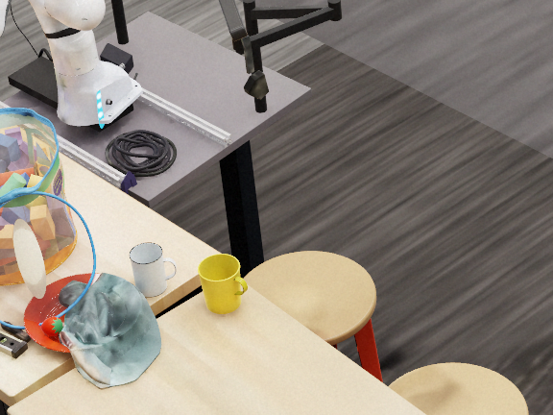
Check whether the distance from the camera to the yellow mug at (224, 274) exceeds 9 m. Return a boolean. Answer: False
The spot at pixel (226, 333): more than 7 m from the lens or not? Return a boolean. Answer: False
Not the pixel distance, the real one: how far is the black spirit level at (3, 343) from the yellow mug at (224, 274)? (in m) Answer: 0.49 m
Camera-to-red plate at (35, 333) range? (in m) Answer: 4.27 m
Given the spot at pixel (464, 294) and the teal cloth at (115, 346), return the one farther from the camera. Answer: The spot at pixel (464, 294)
